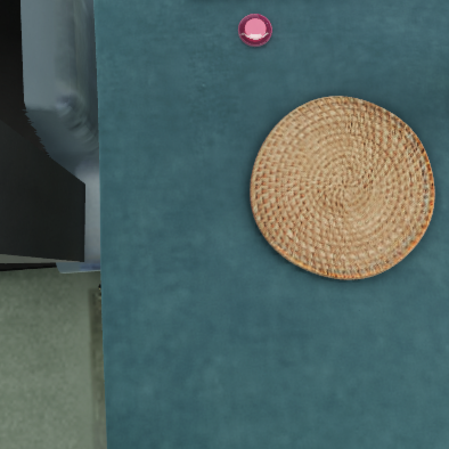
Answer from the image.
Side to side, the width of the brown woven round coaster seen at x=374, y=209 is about 15.5 centimetres.
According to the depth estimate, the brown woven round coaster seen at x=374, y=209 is 45.5 centimetres from the camera.
